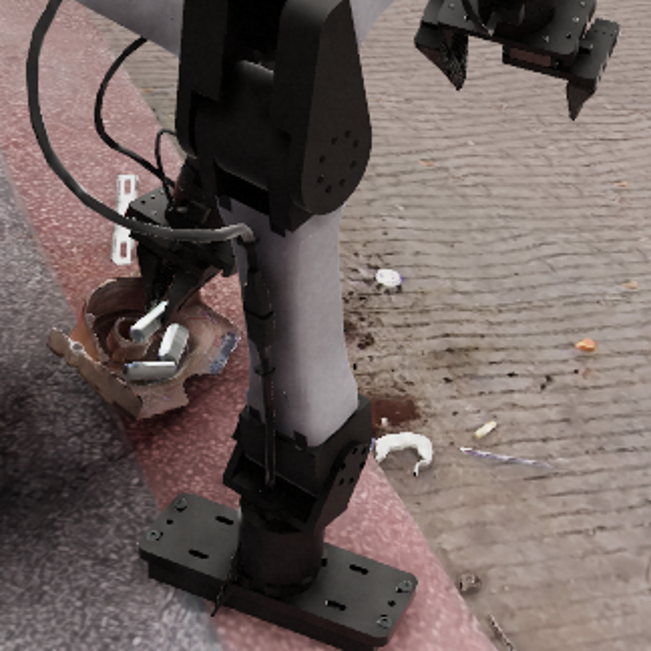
From where the picture was taken, the surface at (x=531, y=163) is about 2.01 meters away.
By my estimate, the surface at (x=388, y=322) is 1.61 meters from the camera.
As the crow flies, the surface at (x=531, y=163) to the surface at (x=250, y=557) is 1.19 meters.
The surface at (x=250, y=557) and the surface at (x=483, y=549) differ in depth, and the closer of them is the surface at (x=250, y=557).
The distance from the surface at (x=31, y=133) to the surface at (x=388, y=322) is 0.46 meters.
